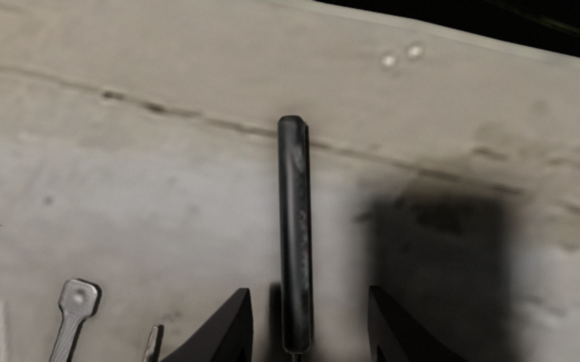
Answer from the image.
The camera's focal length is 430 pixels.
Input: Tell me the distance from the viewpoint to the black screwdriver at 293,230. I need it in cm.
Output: 13.2 cm from the camera.
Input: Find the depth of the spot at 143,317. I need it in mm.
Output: 143 mm.
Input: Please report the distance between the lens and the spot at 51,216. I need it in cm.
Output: Somewhere near 14.5 cm.
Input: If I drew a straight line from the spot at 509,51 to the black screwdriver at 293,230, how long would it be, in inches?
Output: Roughly 3.6 in.
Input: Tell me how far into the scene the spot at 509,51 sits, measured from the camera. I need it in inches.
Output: 5.5 in or so.
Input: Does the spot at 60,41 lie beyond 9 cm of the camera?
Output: yes
